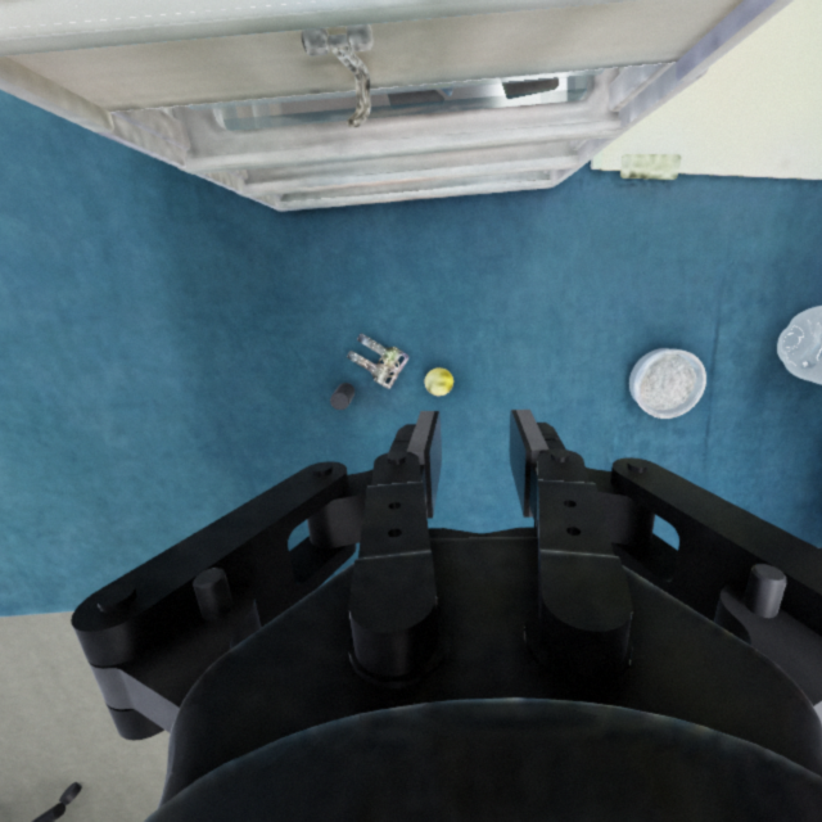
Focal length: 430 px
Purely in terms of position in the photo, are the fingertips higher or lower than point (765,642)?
higher
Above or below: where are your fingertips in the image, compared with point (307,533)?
above
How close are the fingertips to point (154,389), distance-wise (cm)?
32.6 centimeters
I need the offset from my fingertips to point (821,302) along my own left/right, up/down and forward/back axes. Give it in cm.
29.8 centimeters to the right, then 2.3 centimeters up, then 24.1 centimeters forward
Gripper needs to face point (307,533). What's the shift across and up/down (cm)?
15.1 centimeters to the left, then 18.5 centimeters down
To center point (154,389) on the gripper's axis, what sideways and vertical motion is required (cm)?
25.8 centimeters to the left, then 4.3 centimeters down
